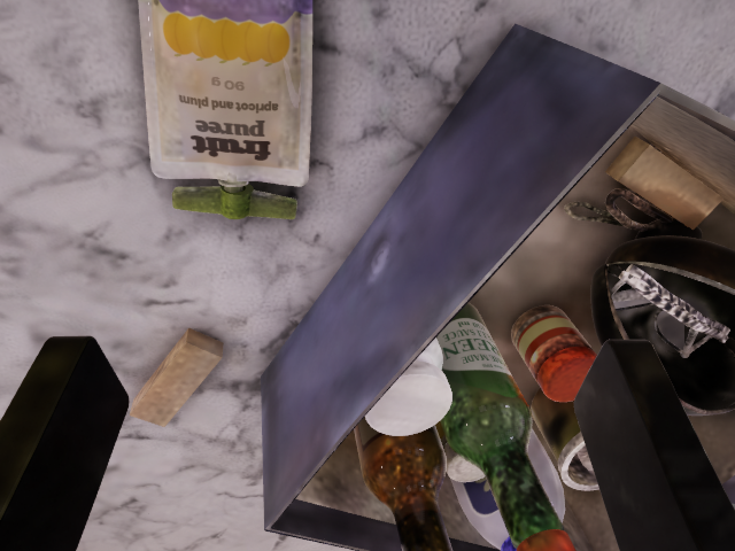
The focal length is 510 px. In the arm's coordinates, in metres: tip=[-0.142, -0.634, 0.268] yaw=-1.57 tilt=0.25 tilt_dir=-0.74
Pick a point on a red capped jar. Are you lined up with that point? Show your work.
Red capped jar: at (536, 325)
Where the gripper would land: (299, 87)
Error right in the image ≈ 0.149 m
Error up in the image ≈ -0.162 m
Image right, in the arm's axes = (cos(yaw), sin(yaw)) = (cos(-1.57), sin(-1.57)) = (0.001, -1.000)
Image up, in the arm's axes = (-sin(yaw), cos(yaw)) = (1.000, 0.001)
Move = error right × image right + error up × image up = 0.149 × (0.001, -1.000) + (-0.162) × (1.000, 0.001) = (-0.162, -0.149) m
Target = tip + move = (-0.142, -0.634) + (-0.162, -0.149) = (-0.304, -0.783) m
Distance to move = √((-0.162)² + (-0.149)²) = 0.220 m
Lined up (within 0.02 m)? 0.220 ≥ 0.02, so no
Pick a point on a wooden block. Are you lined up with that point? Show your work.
Wooden block: at (153, 408)
Where the gripper would land: (299, 87)
Error right in the image ≈ -0.112 m
Error up in the image ≈ -0.203 m
Image right, in the arm's axes = (cos(yaw), sin(yaw)) = (cos(-1.57), sin(-1.57)) = (0.001, -1.000)
Image up, in the arm's axes = (-sin(yaw), cos(yaw)) = (1.000, 0.001)
Move = error right × image right + error up × image up = -0.112 × (0.001, -1.000) + (-0.203) × (1.000, 0.001) = (-0.203, 0.112) m
Target = tip + move = (-0.142, -0.634) + (-0.203, 0.112) = (-0.345, -0.522) m
Distance to move = √((-0.203)² + 0.112²) = 0.232 m
Lined up (within 0.02 m)? 0.232 ≥ 0.02, so no
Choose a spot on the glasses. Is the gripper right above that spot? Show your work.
Glasses: at (650, 294)
Where the gripper would land: (299, 87)
Error right in the image ≈ 0.211 m
Error up in the image ≈ -0.131 m
Image right, in the arm's axes = (cos(yaw), sin(yaw)) = (cos(-1.57), sin(-1.57)) = (0.001, -1.000)
Image up, in the arm's axes = (-sin(yaw), cos(yaw)) = (1.000, 0.001)
Move = error right × image right + error up × image up = 0.211 × (0.001, -1.000) + (-0.131) × (1.000, 0.001) = (-0.131, -0.211) m
Target = tip + move = (-0.142, -0.634) + (-0.131, -0.211) = (-0.273, -0.845) m
Distance to move = √((-0.131)² + (-0.211)²) = 0.248 m
Lined up (within 0.02 m)? 0.248 ≥ 0.02, so no
